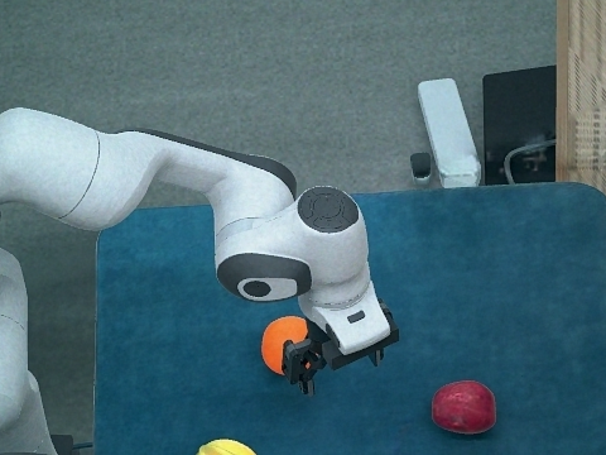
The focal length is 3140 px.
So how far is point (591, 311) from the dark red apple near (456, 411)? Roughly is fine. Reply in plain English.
Close to 1 ft.
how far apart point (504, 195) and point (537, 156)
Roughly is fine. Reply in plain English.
Roughly 3 ft in a straight line.
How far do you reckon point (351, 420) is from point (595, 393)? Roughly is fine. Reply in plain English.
Just about 1 ft.
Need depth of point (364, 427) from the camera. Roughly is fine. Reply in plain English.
Estimated at 13 ft.
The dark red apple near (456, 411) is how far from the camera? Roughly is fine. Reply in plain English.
Depth: 13 ft.
